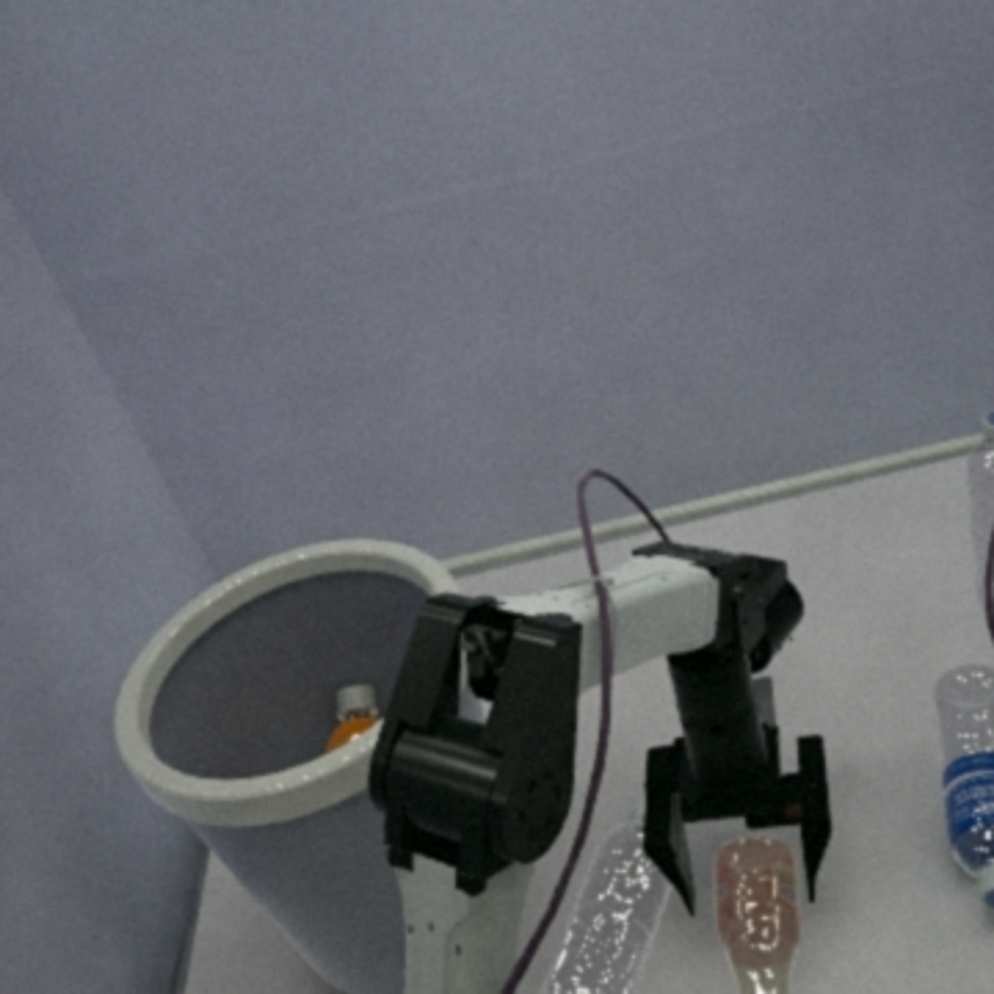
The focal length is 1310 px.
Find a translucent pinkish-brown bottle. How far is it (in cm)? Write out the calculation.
Location: (760, 929)
Opposite edges: (715, 915), (800, 915)
Apparent size = 800 - 715 = 85 px
Actual size ≈ 6.1 cm
Distance from the camera = focal length × actual size / apparent size = 1310 × 6.1 / 85 = 94.0 cm
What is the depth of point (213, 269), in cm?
122.6
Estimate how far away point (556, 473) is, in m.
1.403
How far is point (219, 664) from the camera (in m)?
1.023
